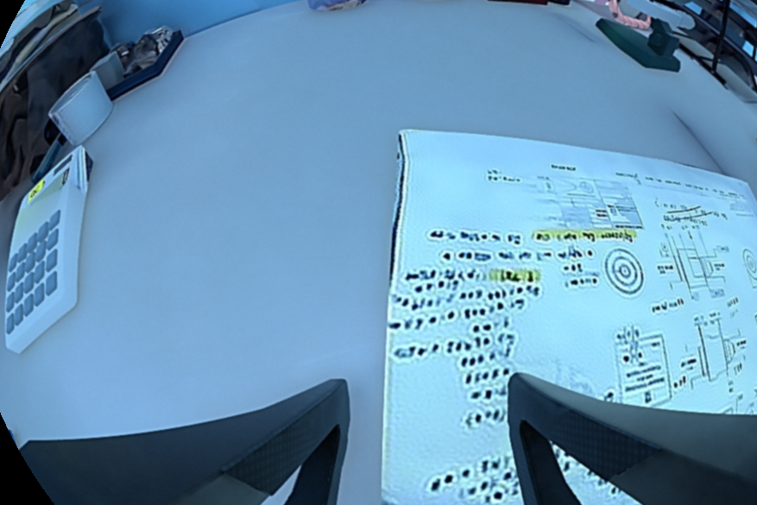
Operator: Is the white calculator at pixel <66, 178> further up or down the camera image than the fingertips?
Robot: Up
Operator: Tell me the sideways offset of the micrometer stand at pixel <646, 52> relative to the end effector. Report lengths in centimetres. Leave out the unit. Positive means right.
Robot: 26.2
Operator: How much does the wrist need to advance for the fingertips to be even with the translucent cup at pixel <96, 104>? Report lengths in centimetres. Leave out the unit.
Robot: 10.7
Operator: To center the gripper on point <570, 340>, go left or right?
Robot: right
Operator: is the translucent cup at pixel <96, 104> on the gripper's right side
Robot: No
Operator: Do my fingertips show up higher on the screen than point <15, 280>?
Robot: No
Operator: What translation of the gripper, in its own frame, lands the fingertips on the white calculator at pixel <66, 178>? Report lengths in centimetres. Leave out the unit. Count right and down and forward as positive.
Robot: [-25.7, -8.0, 5.1]
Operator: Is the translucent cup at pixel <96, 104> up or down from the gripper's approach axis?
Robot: up
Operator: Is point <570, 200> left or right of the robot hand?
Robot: right
